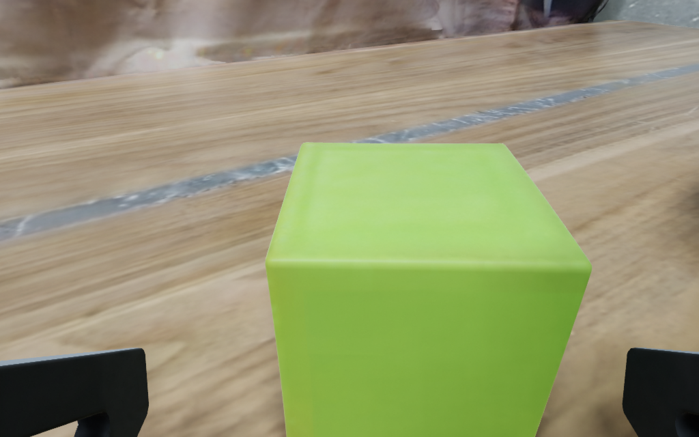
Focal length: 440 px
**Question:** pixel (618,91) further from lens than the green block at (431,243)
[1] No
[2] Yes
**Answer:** 2

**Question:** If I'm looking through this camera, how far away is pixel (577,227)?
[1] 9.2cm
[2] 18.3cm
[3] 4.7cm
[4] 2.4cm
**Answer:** 2

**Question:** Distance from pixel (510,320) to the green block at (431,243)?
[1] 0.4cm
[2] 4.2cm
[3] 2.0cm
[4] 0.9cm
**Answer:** 3

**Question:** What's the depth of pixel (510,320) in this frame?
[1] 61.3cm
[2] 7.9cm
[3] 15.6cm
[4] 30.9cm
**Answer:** 2

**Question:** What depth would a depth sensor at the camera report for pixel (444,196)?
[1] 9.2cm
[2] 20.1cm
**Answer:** 1

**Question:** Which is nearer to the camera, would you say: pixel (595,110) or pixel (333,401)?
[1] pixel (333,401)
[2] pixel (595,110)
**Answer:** 1

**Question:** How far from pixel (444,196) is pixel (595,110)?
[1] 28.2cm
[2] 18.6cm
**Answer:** 1

